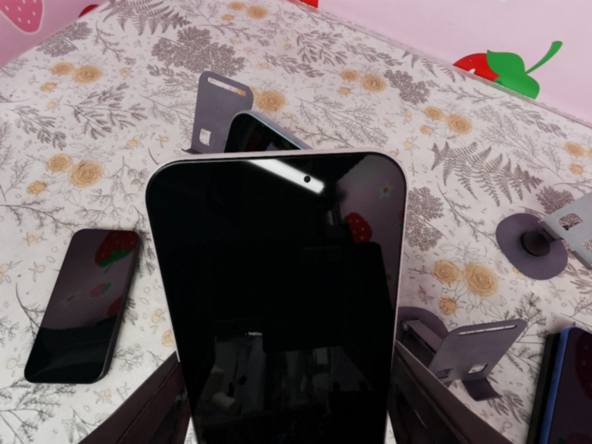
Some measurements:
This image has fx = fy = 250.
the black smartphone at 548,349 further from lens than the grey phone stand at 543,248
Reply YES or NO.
NO
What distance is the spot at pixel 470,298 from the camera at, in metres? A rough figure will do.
I'd estimate 0.28 metres.
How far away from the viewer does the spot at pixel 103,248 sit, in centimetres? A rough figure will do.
27 centimetres from the camera.
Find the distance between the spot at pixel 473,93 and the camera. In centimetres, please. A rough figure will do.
About 41 centimetres.
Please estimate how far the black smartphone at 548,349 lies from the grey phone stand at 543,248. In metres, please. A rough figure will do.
Approximately 0.11 metres.
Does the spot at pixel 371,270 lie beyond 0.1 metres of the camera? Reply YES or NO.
NO
